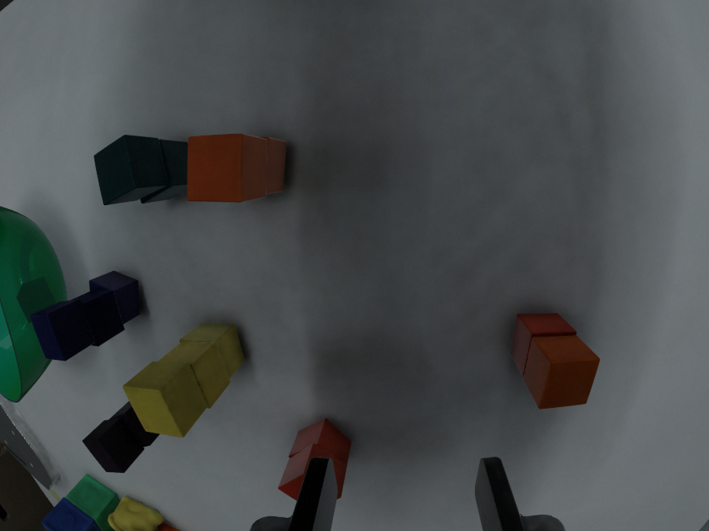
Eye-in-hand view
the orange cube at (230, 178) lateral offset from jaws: Left: 65 millimeters
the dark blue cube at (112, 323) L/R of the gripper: Left
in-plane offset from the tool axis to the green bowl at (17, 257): Left: 240 millimeters; up: 65 millimeters
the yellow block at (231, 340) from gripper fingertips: 122 millimeters
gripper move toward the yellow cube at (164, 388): Left: 98 millimeters; up: 19 millimeters; forward: 9 millimeters
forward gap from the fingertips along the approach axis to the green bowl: 27 millimeters
